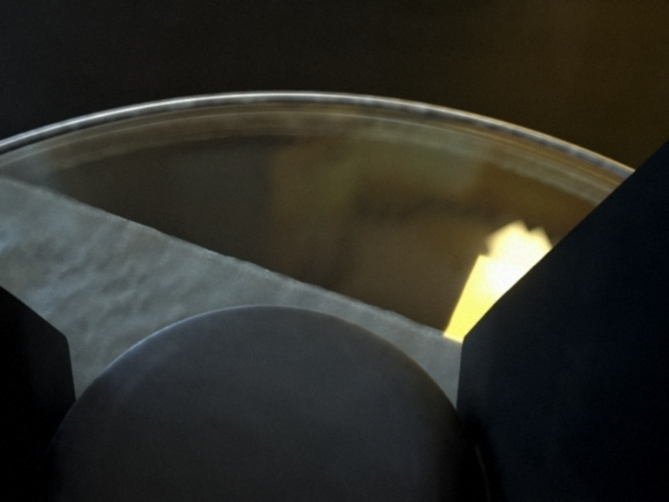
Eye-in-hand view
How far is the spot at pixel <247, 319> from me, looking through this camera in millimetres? 94 mm.
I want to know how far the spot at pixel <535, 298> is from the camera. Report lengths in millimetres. 72 mm.
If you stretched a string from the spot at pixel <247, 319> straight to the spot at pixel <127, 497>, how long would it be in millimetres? 26 mm.
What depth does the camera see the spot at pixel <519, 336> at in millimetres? 76 mm.
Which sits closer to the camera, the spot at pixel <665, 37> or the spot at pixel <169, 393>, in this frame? The spot at pixel <169, 393>.
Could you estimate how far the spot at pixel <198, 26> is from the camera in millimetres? 253 mm.
